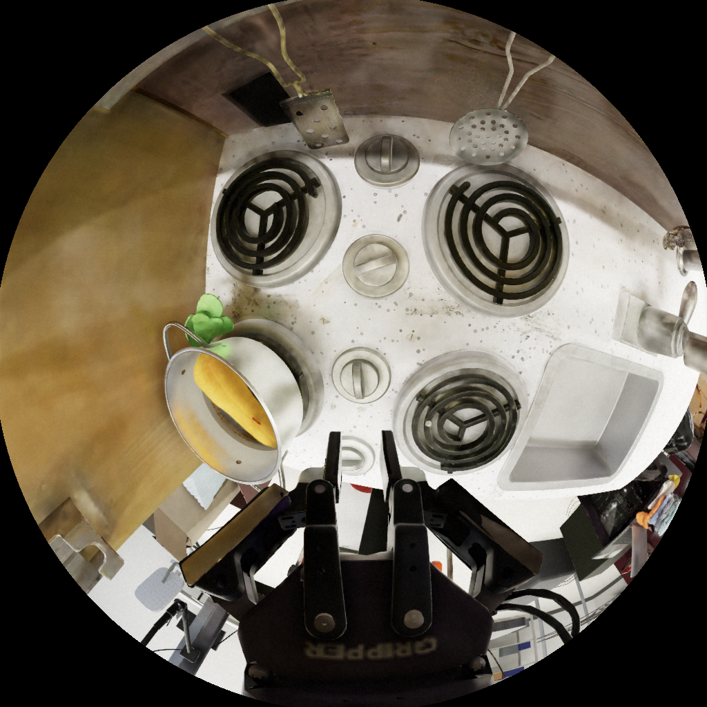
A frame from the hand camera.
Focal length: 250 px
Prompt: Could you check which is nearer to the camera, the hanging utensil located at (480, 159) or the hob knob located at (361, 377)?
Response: The hanging utensil.

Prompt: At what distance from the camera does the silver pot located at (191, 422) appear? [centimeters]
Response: 20.7 centimeters.

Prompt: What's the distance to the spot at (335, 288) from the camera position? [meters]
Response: 0.203 meters.

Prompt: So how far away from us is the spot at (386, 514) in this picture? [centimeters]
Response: 50.8 centimeters.

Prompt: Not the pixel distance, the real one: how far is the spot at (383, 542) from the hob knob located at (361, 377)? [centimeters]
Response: 45.9 centimeters.

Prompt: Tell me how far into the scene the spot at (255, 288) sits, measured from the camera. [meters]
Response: 0.217 meters.

